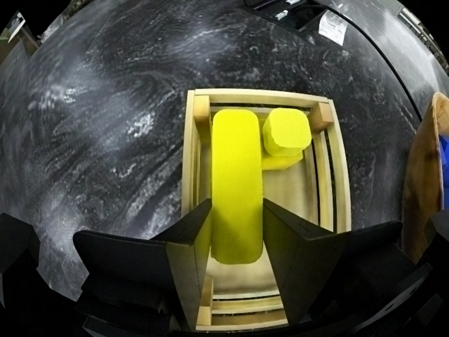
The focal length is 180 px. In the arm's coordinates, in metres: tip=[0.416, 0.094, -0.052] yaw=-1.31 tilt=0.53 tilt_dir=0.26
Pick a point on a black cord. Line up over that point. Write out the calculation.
Black cord: pixel (391, 68)
Where the gripper would land: (234, 206)
Offset right in the picture ≈ 0.283 m
Offset up in the picture ≈ 0.204 m
Picture right, in the arm's axes = (cos(yaw), sin(yaw)) = (cos(-1.31), sin(-1.31)) = (0.258, -0.966)
Picture up, in the arm's axes = (-sin(yaw), cos(yaw)) = (0.966, 0.258)
Move = offset right * picture right + offset up * picture up = 0.283 * (0.258, -0.966) + 0.204 * (0.966, 0.258) = (0.270, -0.221) m
Goal = tip + move = (0.416, 0.094) + (0.270, -0.221) = (0.686, -0.127) m
Distance to move = sqrt(0.270^2 + (-0.221)^2) = 0.349 m
Lined up before moving (within 0.02 m)? 0.349 >= 0.02, so no
